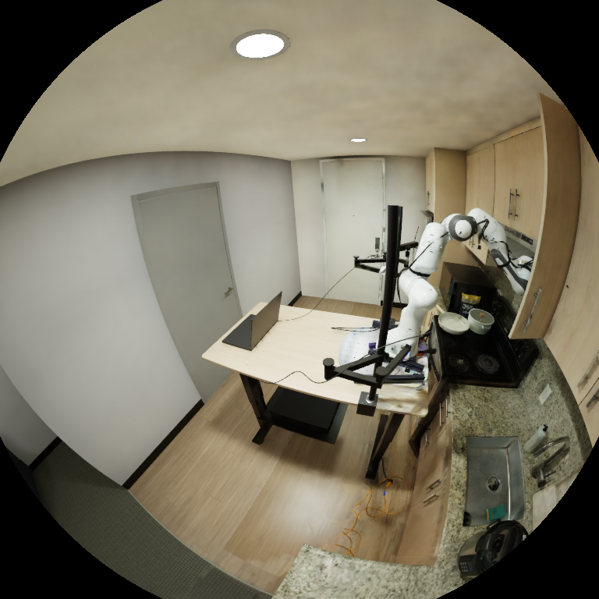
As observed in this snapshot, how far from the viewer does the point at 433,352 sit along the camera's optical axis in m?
1.031

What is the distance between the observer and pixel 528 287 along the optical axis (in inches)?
21.45

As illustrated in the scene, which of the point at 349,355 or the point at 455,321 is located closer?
the point at 349,355

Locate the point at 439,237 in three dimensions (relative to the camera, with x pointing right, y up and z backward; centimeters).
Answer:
(54.4, 24.1, -74.3)

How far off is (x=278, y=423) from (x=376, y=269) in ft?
4.440

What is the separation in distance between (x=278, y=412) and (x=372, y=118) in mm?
2257

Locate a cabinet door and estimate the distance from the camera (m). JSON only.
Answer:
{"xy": [505, 154], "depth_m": 0.843}

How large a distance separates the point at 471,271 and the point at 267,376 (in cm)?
224.1

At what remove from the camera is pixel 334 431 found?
149.9cm

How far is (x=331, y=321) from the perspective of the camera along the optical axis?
1.430m

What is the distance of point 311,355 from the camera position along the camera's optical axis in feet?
3.822

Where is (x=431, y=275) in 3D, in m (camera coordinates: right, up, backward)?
(1.579, 0.284, -2.385)

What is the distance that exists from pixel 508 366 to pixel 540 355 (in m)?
0.302

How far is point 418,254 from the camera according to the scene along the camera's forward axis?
82.7cm

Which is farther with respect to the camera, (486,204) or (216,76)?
(486,204)

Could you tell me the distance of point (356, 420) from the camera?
6.253ft

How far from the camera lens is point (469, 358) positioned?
1.260m

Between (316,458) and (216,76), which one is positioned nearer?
(216,76)
